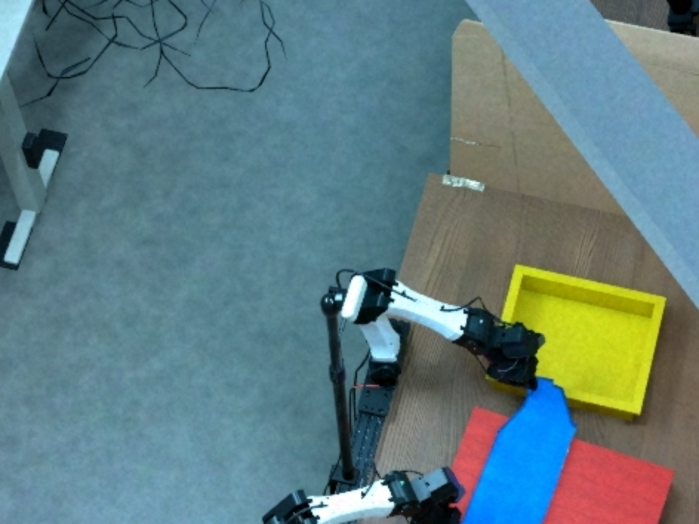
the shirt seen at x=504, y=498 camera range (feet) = 14.6
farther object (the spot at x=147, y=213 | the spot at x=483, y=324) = spot at x=147, y=213
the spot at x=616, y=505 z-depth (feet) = 14.6
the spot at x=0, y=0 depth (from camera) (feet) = 17.2
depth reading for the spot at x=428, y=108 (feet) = 19.4
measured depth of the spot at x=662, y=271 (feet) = 15.8
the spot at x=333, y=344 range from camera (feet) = 13.0
